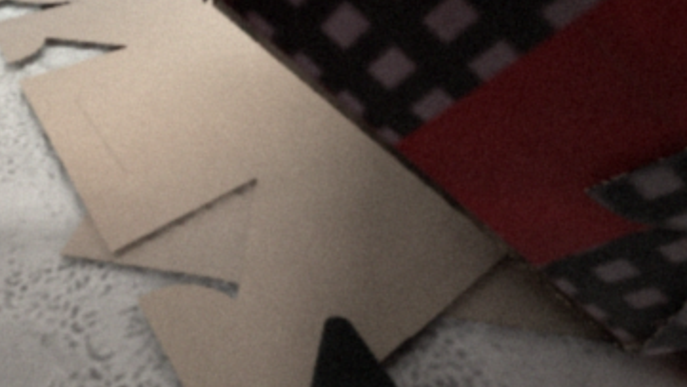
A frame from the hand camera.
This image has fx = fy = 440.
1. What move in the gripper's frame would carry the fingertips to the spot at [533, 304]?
Right 6.4cm / down 2.1cm / forward 3.4cm.
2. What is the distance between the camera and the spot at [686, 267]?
Approx. 9.3cm.
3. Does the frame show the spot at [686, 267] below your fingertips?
No.
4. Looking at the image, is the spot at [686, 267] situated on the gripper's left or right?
Right.
